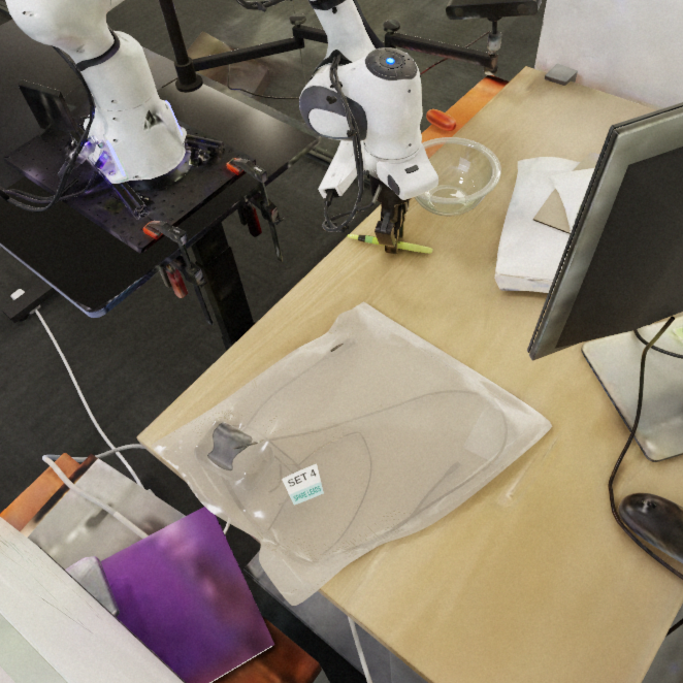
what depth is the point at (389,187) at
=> 995 mm
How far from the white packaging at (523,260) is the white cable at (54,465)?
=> 863 mm
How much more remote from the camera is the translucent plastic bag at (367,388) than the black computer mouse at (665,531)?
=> 171 mm
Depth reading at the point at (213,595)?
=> 968 mm
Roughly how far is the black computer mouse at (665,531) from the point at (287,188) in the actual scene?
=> 1841 mm
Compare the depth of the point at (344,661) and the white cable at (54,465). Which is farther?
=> The point at (344,661)
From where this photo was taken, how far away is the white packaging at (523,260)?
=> 1080 mm
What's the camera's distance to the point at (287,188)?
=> 2361 mm
